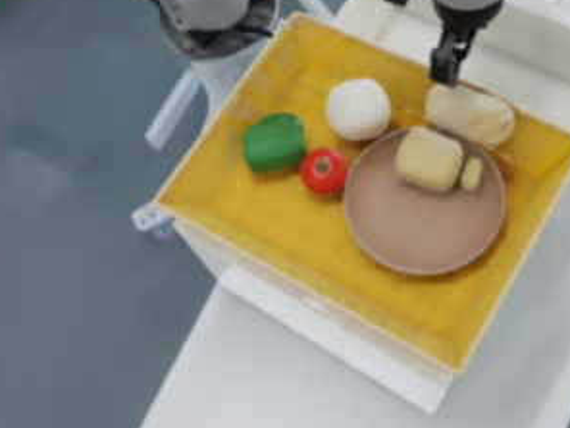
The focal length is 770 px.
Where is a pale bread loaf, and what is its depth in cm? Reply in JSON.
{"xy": [480, 116], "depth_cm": 95.1}
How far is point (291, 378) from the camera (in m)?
1.277
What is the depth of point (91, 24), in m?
2.488
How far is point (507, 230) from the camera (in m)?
0.963
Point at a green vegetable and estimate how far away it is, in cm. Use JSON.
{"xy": [268, 145], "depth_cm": 98.8}
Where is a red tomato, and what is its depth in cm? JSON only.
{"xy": [318, 174], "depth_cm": 97.7}
